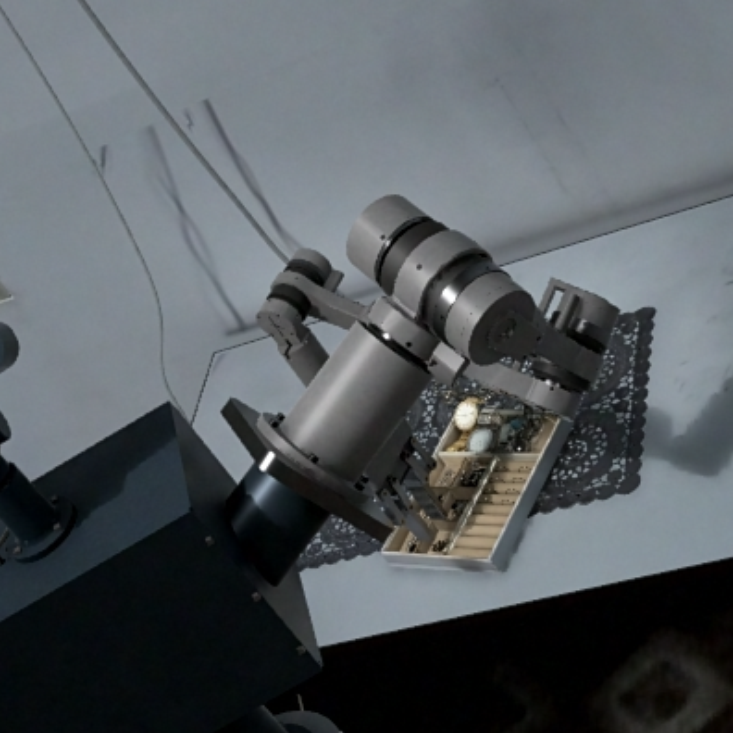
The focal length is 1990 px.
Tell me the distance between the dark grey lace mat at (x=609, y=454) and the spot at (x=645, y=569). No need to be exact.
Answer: 0.2 m
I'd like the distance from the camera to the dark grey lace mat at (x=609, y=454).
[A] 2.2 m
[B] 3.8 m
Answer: [A] 2.2 m
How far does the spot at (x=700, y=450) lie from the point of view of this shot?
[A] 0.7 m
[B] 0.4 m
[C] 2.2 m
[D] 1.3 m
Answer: [C] 2.2 m
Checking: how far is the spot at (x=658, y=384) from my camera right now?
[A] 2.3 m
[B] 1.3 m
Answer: [A] 2.3 m
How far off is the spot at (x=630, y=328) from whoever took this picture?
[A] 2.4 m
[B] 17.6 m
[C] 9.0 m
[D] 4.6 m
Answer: [A] 2.4 m
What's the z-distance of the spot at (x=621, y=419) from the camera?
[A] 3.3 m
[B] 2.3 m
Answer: [B] 2.3 m
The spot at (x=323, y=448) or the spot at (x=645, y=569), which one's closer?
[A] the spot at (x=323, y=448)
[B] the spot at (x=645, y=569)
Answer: [A] the spot at (x=323, y=448)
